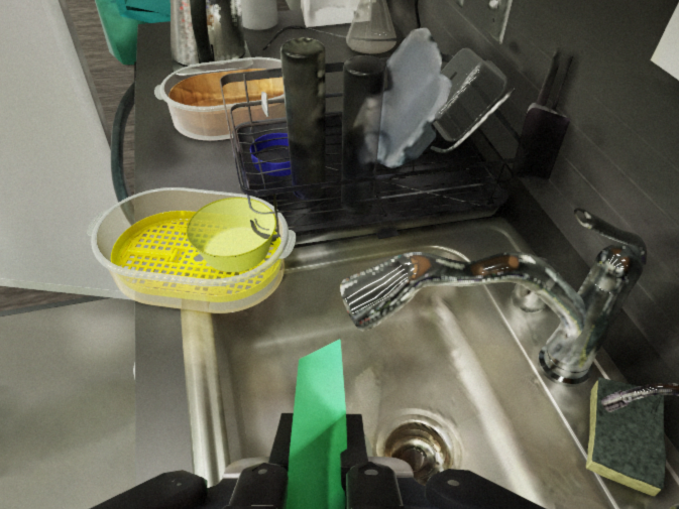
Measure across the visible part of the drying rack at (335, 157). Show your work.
Actual span ≈ 52.6 cm
Edges: (232, 146), (569, 120)
Span in the image = √((569 - 232)² + (146 - 120)²) = 338 px
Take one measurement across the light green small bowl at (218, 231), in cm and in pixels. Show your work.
Actual span ≈ 11.6 cm
Edges: (195, 212), (267, 254)
Span in the image = √((267 - 195)² + (254 - 212)²) = 83 px
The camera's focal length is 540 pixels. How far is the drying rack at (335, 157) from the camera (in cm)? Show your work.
Distance from the camera = focal length × actual span / span in the image = 540 × 52.6 / 338 = 84.0 cm
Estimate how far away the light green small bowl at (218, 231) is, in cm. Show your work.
Distance from the camera = focal length × actual span / span in the image = 540 × 11.6 / 83 = 75.5 cm
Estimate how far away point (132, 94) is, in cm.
125.2
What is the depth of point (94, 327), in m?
1.80
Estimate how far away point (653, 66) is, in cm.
58.8
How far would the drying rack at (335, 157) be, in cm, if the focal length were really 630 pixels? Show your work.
Distance from the camera = focal length × actual span / span in the image = 630 × 52.6 / 338 = 98.0 cm
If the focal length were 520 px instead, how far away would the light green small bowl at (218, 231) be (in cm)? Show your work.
Distance from the camera = focal length × actual span / span in the image = 520 × 11.6 / 83 = 72.7 cm
